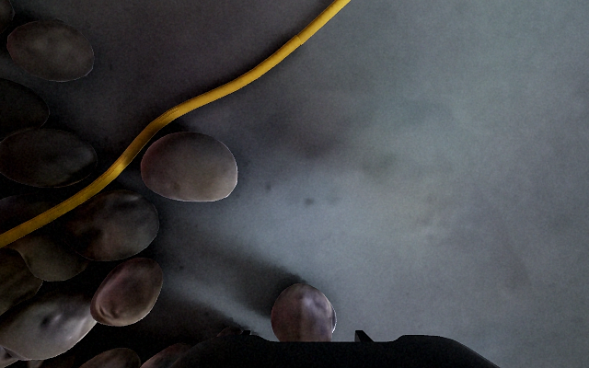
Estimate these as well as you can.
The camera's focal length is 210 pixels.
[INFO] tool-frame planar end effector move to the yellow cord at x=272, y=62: Left 18 mm; up 158 mm.
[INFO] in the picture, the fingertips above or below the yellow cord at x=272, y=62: Below.
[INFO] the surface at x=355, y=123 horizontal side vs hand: Right.
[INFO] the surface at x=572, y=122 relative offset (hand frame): Right 172 mm; up 125 mm; forward 27 mm.
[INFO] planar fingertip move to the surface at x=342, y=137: Right 26 mm; up 115 mm.
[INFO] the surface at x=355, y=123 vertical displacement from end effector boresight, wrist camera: Up 124 mm.
